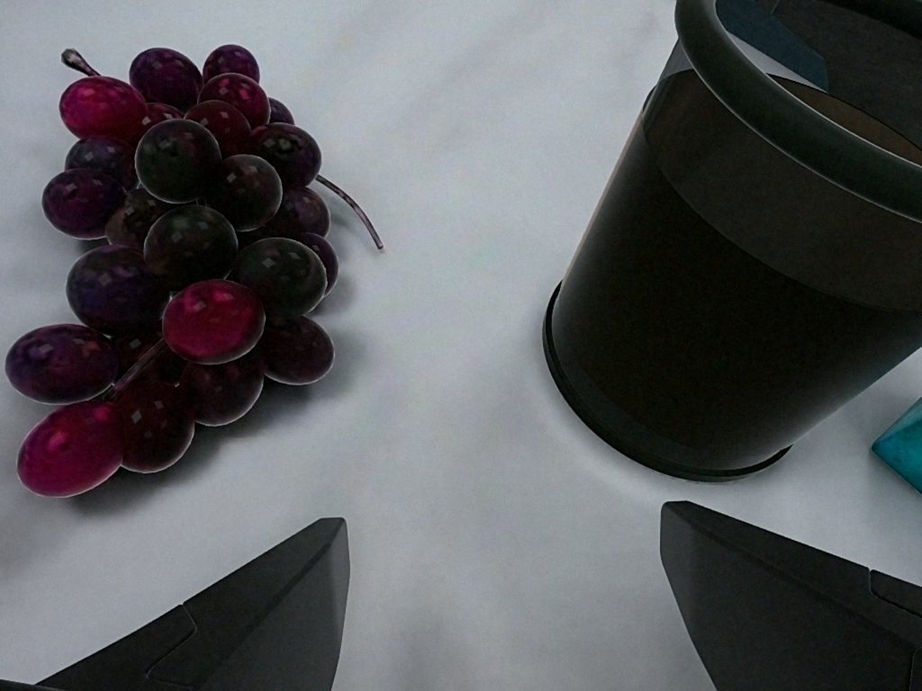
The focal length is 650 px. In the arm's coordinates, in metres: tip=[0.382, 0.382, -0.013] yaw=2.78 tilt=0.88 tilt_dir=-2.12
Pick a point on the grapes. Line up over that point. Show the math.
Grapes: at (223, 196)
Going straight down, the gripper lands at: (448, 620)
Error right in the picture ≈ -0.060 m
Error up in the picture ≈ 0.087 m
Picture right, in the arm's axes = (cos(yaw), sin(yaw)) = (cos(2.78), sin(2.78)) = (-0.935, 0.354)
Picture up, in the arm's axes = (-sin(yaw), cos(yaw)) = (-0.354, -0.935)
Move = error right × picture right + error up × picture up = -0.060 × (-0.935, 0.354) + 0.087 × (-0.354, -0.935) = (0.025, -0.103) m
New position = tip + move = (0.382, 0.382) + (0.025, -0.103) = (0.407, 0.279) m
Length of the move = √(0.025² + (-0.103)²) = 0.106 m
Already lined up (within 0.02 m)? 0.106 ≥ 0.02, so no
